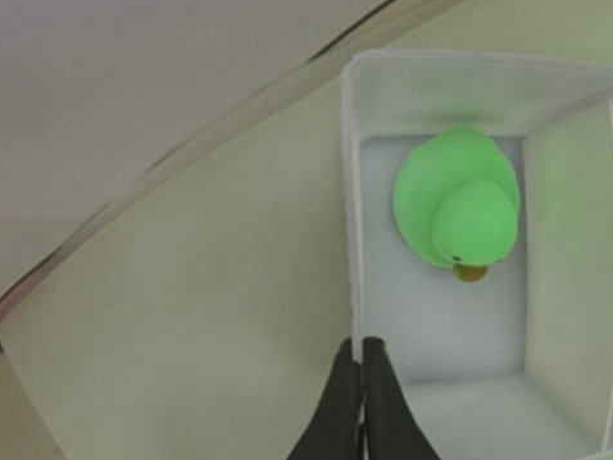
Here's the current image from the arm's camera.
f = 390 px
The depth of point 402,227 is 13.7 cm.
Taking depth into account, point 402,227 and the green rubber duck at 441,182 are 2.3 cm apart.
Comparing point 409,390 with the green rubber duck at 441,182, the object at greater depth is point 409,390.
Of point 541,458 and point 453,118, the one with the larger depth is point 453,118.
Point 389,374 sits 7.8 cm from the camera.
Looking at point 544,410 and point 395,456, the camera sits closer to point 395,456.
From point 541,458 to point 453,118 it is 11.8 cm.
